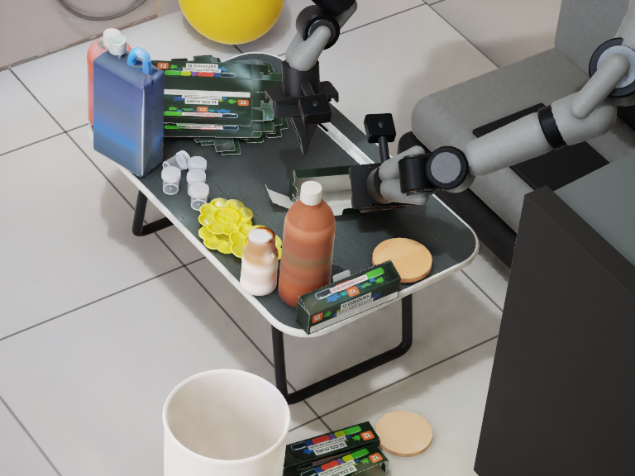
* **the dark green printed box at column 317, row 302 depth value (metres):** 3.15
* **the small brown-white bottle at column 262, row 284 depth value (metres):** 3.20
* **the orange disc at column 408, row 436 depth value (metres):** 3.36
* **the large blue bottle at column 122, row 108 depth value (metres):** 3.32
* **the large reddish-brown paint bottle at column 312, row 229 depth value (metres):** 3.10
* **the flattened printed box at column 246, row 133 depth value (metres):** 3.47
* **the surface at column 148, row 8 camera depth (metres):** 4.09
